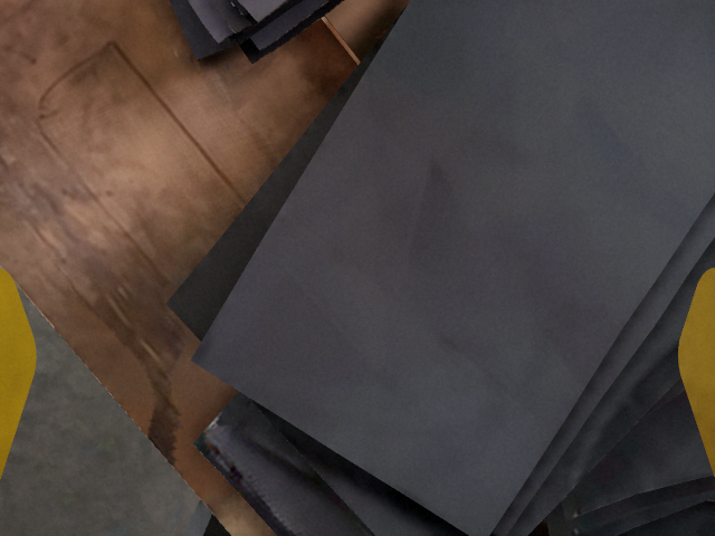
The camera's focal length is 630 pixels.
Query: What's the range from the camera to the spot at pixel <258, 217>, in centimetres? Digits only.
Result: 28.0
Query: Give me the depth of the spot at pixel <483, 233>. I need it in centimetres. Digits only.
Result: 23.2
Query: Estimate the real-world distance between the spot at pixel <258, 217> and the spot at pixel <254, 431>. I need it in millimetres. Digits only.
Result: 104
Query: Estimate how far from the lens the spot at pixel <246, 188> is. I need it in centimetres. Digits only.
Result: 32.1
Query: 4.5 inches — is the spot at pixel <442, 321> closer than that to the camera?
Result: no
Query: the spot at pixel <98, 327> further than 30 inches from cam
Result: no
